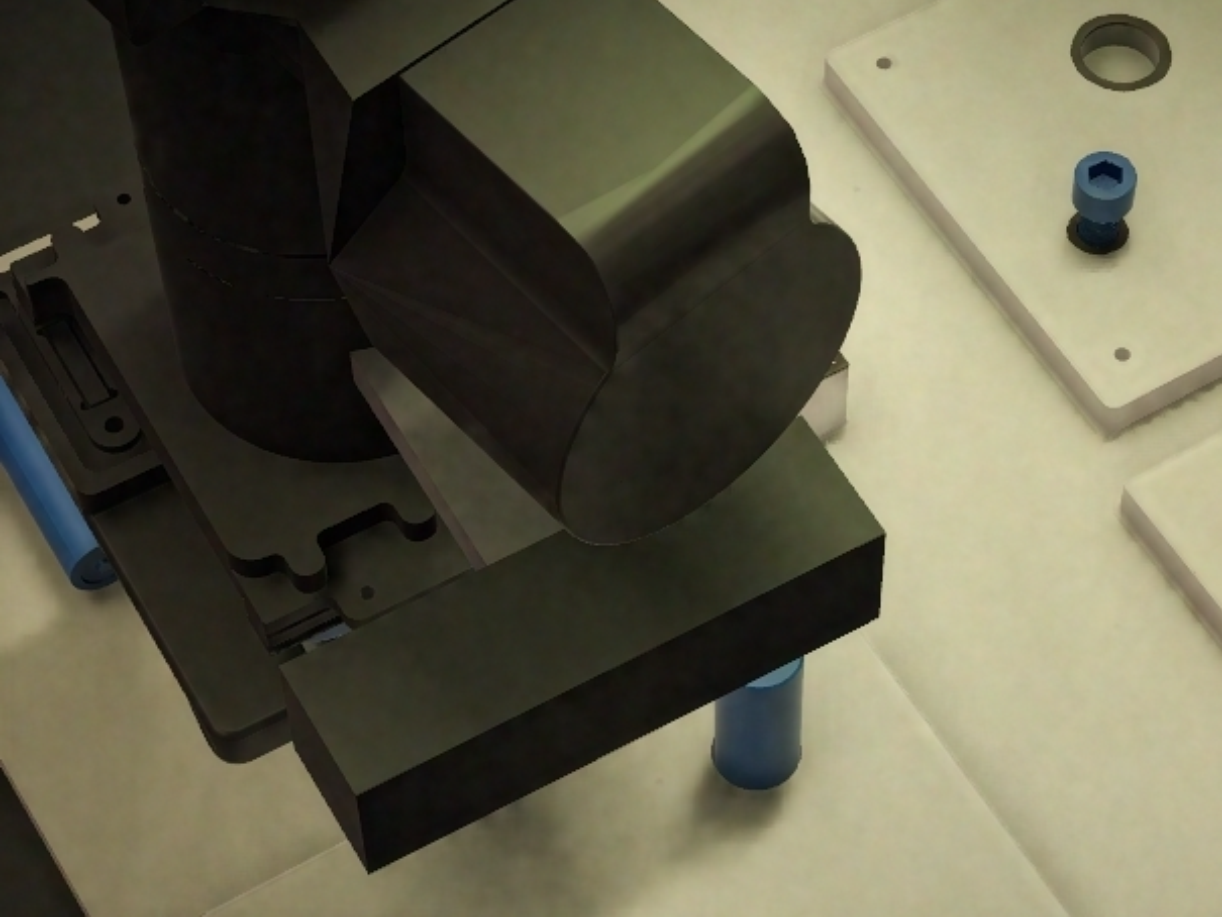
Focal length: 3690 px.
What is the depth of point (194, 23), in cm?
52.1
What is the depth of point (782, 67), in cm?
80.6
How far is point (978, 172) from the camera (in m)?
0.779
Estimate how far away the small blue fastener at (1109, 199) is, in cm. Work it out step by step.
Actual span ≈ 1.3 cm
Endpoints: (1070, 195), (1133, 202)
Span in the image = √((1133 - 1070)² + (202 - 195)²) = 63 px
Depth = focal length · actual span / span in the image = 3690 · 1.3 / 63 = 76.1 cm
